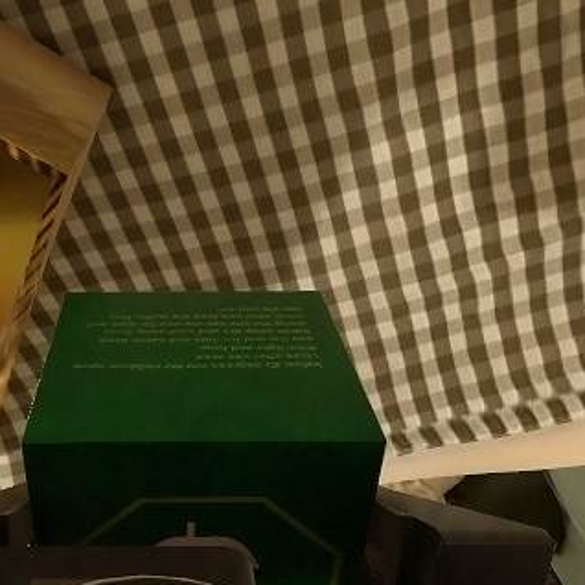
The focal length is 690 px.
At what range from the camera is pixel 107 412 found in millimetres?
146

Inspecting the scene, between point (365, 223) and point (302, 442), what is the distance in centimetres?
26.6

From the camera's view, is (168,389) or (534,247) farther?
(534,247)

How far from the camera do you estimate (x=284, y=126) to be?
0.371 m

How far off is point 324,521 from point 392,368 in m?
0.284

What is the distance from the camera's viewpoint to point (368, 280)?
0.414 metres

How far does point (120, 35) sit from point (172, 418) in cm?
25.3

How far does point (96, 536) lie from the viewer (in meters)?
0.147

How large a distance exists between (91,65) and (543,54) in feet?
0.724

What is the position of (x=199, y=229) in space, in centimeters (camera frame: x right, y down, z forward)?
(-5.3, -3.5, 39.0)

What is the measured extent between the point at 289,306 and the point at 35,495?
91 millimetres

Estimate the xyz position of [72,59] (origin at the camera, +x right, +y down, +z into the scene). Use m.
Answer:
(-0.110, -0.114, 0.341)

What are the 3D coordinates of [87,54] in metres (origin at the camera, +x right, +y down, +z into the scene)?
(-0.102, -0.117, 0.341)

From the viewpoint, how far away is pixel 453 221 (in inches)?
15.93

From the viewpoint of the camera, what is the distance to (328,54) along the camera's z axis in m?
0.359

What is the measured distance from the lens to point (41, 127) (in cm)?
22.9

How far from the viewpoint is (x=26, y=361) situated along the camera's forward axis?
407 mm

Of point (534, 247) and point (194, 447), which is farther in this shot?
point (534, 247)

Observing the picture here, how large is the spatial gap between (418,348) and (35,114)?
27.3 cm

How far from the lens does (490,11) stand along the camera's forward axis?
14.23 inches
